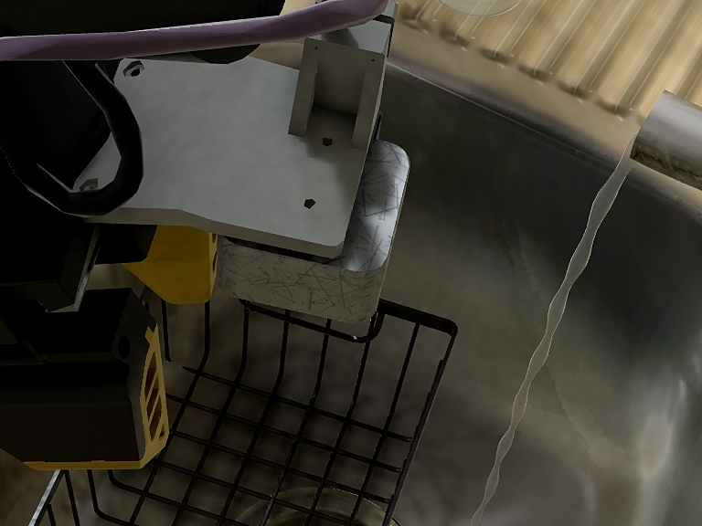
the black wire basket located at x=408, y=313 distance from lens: 102.4 cm
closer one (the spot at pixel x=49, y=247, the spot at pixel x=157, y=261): the spot at pixel x=49, y=247
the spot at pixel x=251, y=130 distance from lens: 46.7 cm
